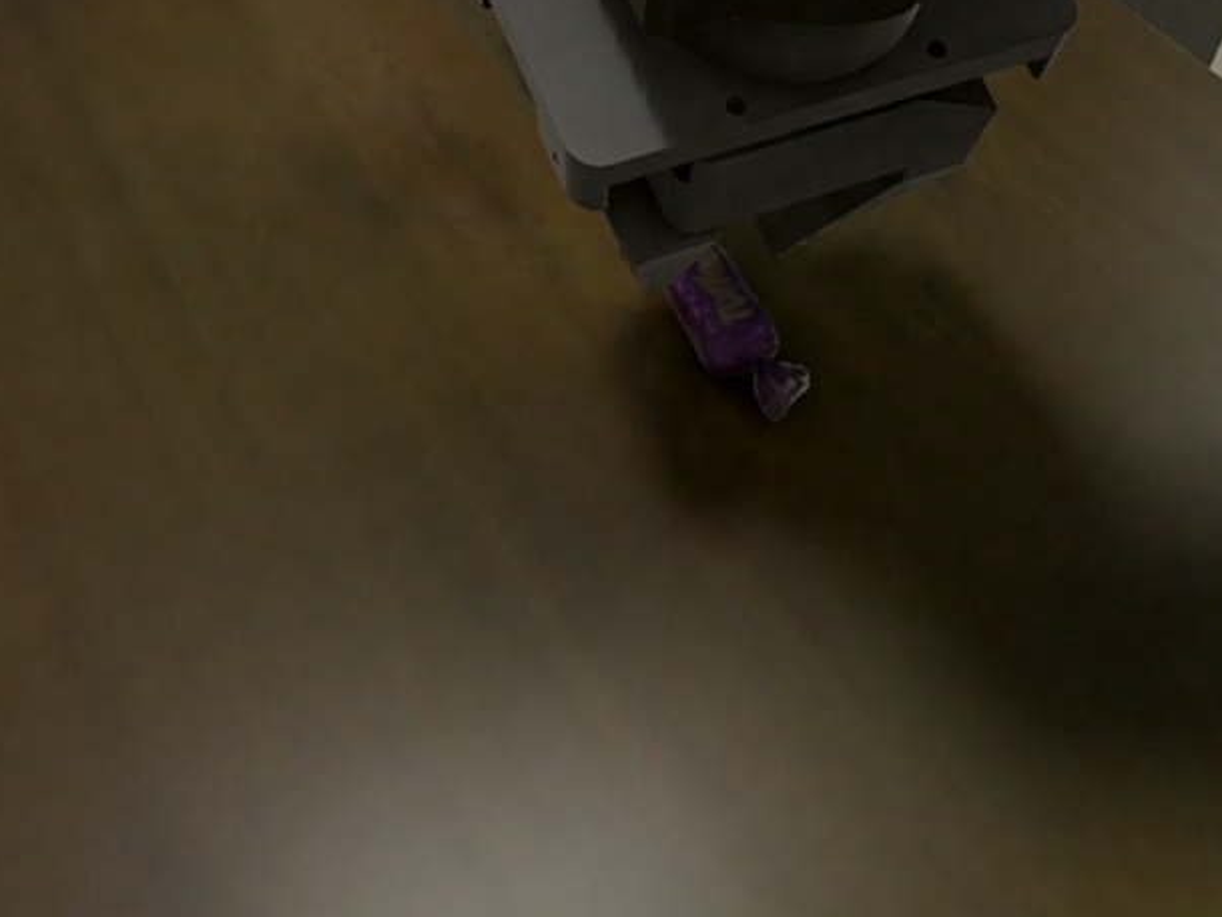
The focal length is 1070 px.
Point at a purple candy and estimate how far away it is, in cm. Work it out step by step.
Pixel: (723, 330)
Edges: (702, 362), (768, 317)
Apparent size = √((768 − 702)² + (362 − 317)²) = 80 px
Actual size ≈ 2.1 cm
Depth = focal length × actual size / apparent size = 1070 × 2.1 / 80 = 28.1 cm
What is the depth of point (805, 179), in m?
0.211
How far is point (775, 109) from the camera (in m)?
0.187
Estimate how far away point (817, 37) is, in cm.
17.9
